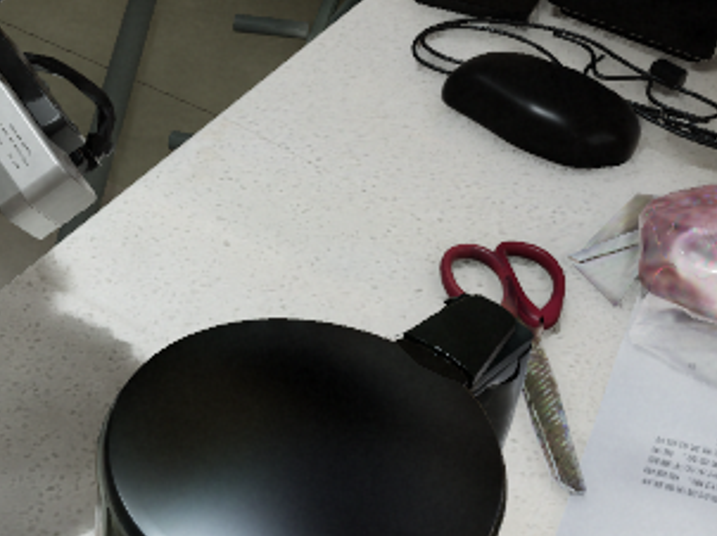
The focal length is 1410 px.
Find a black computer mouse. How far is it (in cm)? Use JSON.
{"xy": [578, 134], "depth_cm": 82.6}
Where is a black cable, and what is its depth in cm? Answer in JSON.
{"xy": [663, 69], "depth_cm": 89.8}
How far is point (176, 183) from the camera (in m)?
0.799
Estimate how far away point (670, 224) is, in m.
0.744
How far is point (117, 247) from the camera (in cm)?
75.5
